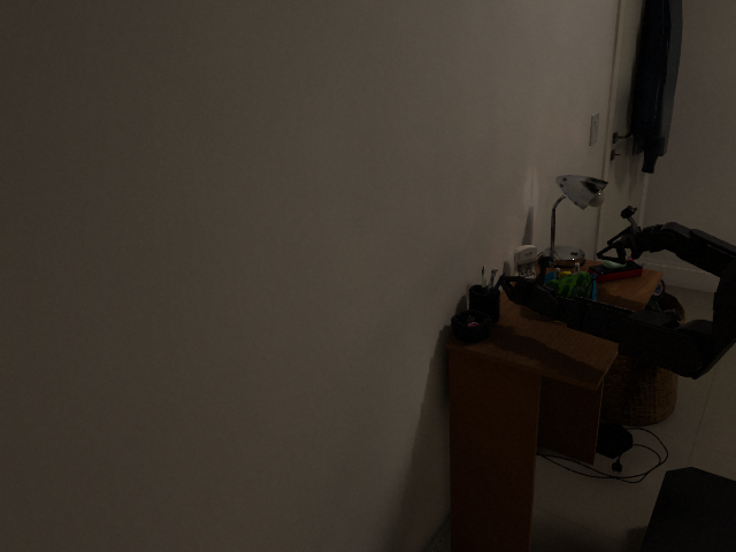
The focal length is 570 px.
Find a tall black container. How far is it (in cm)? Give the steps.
Position in the image: (493, 306)
Edge pixels: (469, 304), (500, 304)
Size in the image = 500 - 469 = 31 px
Physical size ~ 8.3 cm
Depth = focal length * physical size / size in the image = 570 * 8.3 / 31 = 152.6 cm
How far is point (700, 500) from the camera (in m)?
1.67
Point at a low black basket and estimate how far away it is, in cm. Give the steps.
Position in the image: (460, 326)
Edge pixels: (450, 326), (491, 326)
Size in the image = 491 - 450 = 41 px
Physical size ~ 10.5 cm
Depth = focal length * physical size / size in the image = 570 * 10.5 / 41 = 146.0 cm
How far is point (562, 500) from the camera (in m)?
2.02
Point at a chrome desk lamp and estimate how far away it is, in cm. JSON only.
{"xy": [593, 194], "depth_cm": 173.1}
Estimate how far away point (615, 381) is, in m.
2.29
